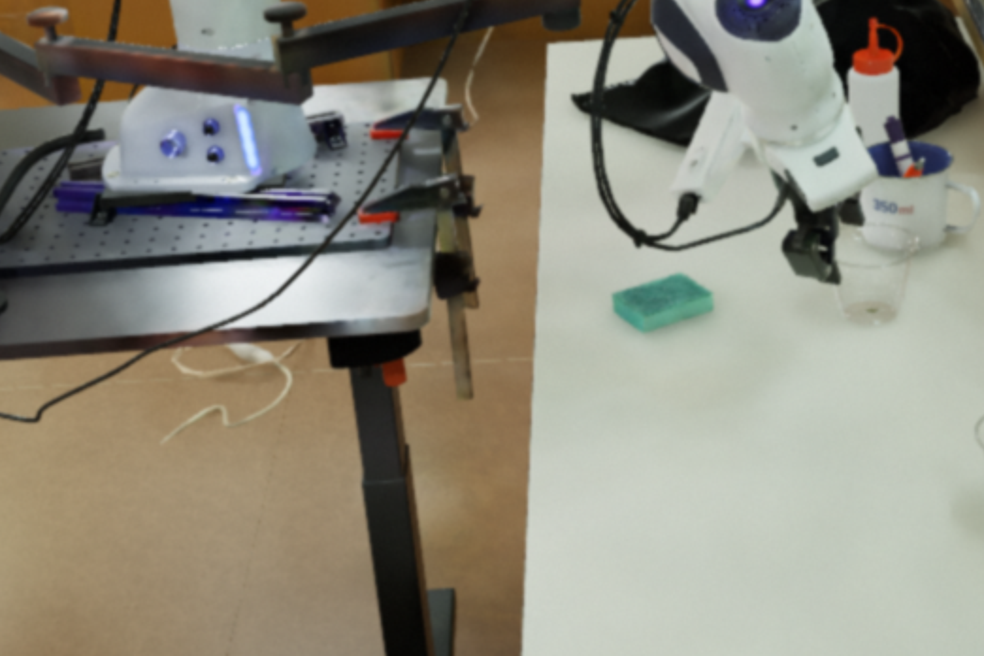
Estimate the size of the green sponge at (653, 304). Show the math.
Real size ≈ 9.3 cm
Opposite edges: (618, 316), (708, 288)
Apparent size = √((708 - 618)² + (316 - 288)²) = 94 px
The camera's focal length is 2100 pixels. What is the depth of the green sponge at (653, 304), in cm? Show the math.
Depth = focal length · real size / apparent size = 2100 · 9.3 / 94 = 207.8 cm
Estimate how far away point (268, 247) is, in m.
2.076
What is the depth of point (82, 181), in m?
2.190
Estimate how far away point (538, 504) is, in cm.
178.4
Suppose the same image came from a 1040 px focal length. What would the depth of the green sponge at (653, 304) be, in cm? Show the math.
Depth = focal length · real size / apparent size = 1040 · 9.3 / 94 = 102.9 cm
